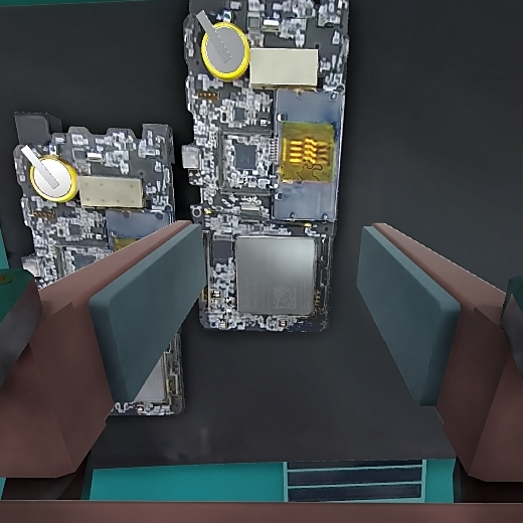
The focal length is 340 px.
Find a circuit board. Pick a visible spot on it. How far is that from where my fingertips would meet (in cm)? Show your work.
Where the fingertips would meet: pixel (281, 253), depth: about 11.0 cm
Circuit board: pixel (278, 252), depth: about 17.4 cm
Forward = object depth - fingertip depth = 17.4 - 11.0 = 6.4 cm
Right of the fingertips: about -0.3 cm
Down from the fingertips: about -1.1 cm
Total distance = sqrt(forward^2 + right^2 + down^2) = sqrt(6.4^2 + (-0.3)^2 + (-1.1)^2) = 6.5 cm
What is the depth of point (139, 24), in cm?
15.7
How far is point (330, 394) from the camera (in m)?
0.204
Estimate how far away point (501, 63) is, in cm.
15.8
